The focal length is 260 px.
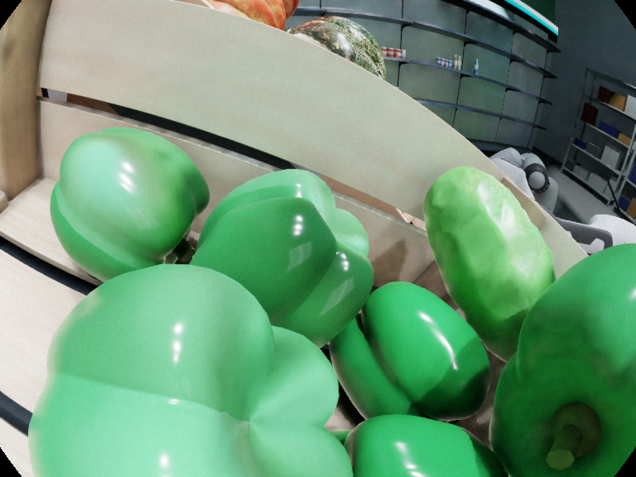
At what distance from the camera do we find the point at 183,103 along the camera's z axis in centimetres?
10.3

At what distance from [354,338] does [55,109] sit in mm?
211

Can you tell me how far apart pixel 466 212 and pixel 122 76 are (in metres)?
0.17

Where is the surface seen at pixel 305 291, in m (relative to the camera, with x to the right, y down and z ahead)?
(-0.004, 0.016, 0.080)

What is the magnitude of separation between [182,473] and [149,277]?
0.093 feet

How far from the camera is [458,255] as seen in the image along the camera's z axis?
10.1 centimetres

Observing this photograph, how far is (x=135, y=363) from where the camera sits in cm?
2.5

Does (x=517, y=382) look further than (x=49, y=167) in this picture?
No

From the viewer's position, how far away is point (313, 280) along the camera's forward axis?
0.08 m

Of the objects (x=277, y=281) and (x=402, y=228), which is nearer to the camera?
(x=277, y=281)

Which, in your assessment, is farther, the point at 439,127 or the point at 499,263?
the point at 439,127

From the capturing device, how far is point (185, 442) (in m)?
0.02

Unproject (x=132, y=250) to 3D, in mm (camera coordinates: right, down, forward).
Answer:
(-64, 4, 74)

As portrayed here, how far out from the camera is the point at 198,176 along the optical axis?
0.324 feet

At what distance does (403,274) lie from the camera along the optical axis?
0.628 ft

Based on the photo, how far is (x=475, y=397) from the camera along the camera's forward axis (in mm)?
71
